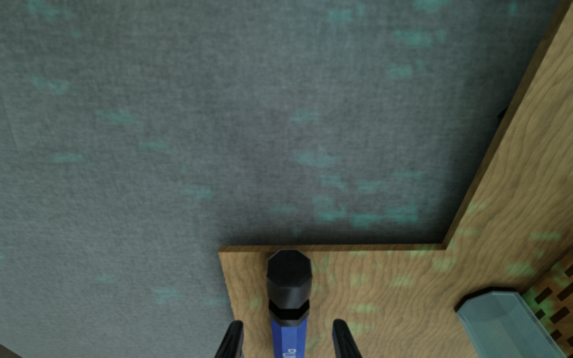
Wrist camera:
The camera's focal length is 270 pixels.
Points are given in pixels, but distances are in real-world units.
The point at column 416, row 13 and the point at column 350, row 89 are 42 mm apart.
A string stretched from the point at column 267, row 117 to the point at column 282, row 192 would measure 43 mm.
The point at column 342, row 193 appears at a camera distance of 153 mm.
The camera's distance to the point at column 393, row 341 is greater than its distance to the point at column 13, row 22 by 95 mm.
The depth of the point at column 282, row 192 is 154 mm.
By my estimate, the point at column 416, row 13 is 120 mm from the camera.
